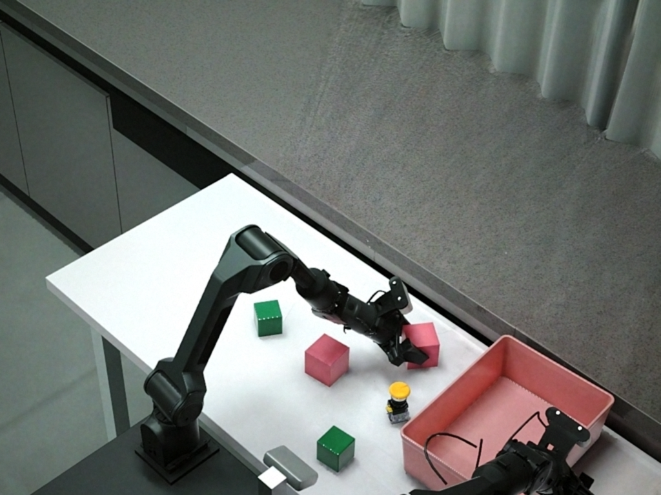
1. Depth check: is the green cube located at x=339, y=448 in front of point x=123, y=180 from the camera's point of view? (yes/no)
yes
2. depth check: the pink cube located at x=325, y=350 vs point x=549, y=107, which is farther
point x=549, y=107
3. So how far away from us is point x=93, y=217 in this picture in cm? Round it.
335 centimetres
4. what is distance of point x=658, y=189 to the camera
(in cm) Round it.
252 centimetres
